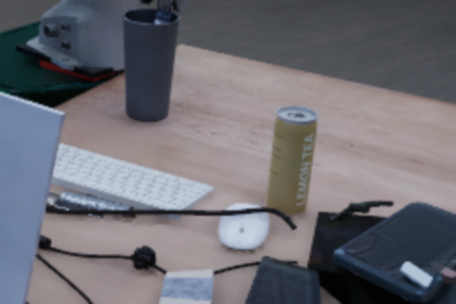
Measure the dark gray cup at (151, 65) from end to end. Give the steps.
True size ≈ 17.4 cm
Edges: (151, 8), (151, 121)
Size in pixels = 121 - 8 = 113 px
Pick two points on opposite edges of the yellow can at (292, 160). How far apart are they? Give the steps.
True size ≈ 5.3 cm
Edges: (270, 157), (312, 163)
Size in pixels = √((312 - 270)² + (163 - 157)²) = 42 px
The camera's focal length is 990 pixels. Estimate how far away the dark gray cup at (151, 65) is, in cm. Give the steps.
Depth = focal length · true size / size in pixels = 990 · 17.4 / 113 = 152.4 cm
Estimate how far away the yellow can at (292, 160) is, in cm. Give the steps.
Depth = focal length · true size / size in pixels = 990 · 5.3 / 42 = 124.9 cm
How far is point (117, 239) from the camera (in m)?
1.207
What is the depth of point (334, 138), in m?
1.526
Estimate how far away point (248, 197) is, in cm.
132.9
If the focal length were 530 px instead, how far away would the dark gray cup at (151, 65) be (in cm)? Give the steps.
Depth = focal length · true size / size in pixels = 530 · 17.4 / 113 = 81.6 cm
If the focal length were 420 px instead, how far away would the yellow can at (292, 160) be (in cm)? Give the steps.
Depth = focal length · true size / size in pixels = 420 · 5.3 / 42 = 53.0 cm
